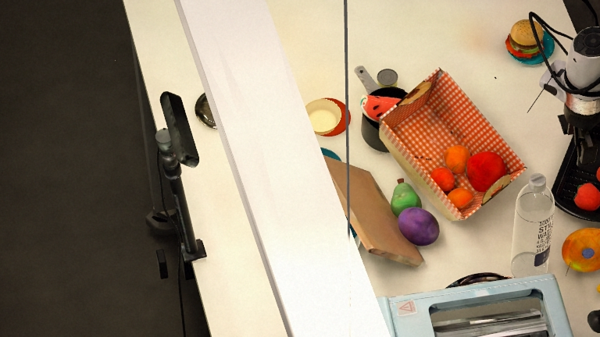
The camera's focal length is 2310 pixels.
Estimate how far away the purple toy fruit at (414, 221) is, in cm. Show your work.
Real span ≈ 8.6 cm
Edges: (403, 210), (434, 241)
Apparent span = sqrt((434 - 403)^2 + (241 - 210)^2) = 44 px
Depth = focal length * real span / apparent span = 2310 * 8.6 / 44 = 451.5 cm
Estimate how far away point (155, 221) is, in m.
5.464
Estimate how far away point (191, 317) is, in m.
5.374
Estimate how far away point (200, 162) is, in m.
4.683
